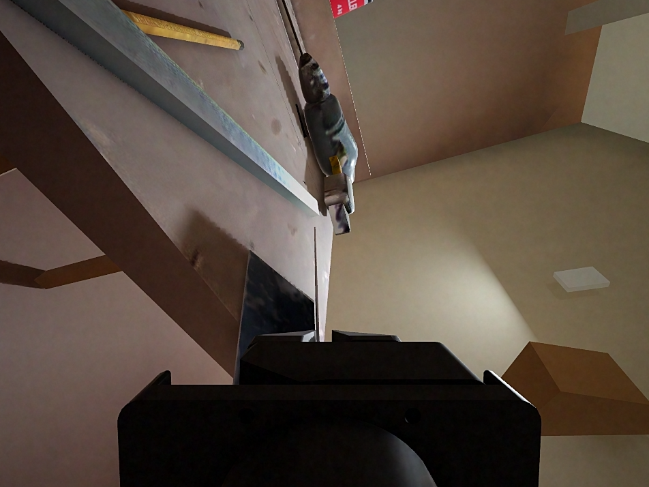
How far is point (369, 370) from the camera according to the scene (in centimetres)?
7.7

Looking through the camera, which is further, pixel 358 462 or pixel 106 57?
pixel 106 57

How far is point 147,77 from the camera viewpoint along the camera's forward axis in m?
0.11

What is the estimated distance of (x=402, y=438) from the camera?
0.207 ft

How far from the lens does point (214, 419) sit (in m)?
0.06

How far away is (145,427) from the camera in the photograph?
6.2cm

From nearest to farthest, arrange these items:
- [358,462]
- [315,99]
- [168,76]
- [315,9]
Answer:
[358,462]
[168,76]
[315,99]
[315,9]

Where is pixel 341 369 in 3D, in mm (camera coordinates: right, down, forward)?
(5, 38, 79)

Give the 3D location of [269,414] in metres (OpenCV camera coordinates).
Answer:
(-0.013, 0.041, 0.062)

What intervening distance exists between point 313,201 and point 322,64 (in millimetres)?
392

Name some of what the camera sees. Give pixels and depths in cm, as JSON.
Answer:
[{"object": "yellow pencil", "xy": [151, 26], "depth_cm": 12.2}, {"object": "metal ruler", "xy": [118, 41], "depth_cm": 9.6}]

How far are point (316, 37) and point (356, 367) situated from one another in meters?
0.63

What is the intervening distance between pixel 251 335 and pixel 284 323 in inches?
1.89

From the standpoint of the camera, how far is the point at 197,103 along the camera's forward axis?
0.14m

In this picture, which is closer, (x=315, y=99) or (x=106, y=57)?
(x=106, y=57)

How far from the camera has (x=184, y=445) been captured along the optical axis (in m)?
0.06

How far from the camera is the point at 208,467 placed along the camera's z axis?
6.3 centimetres
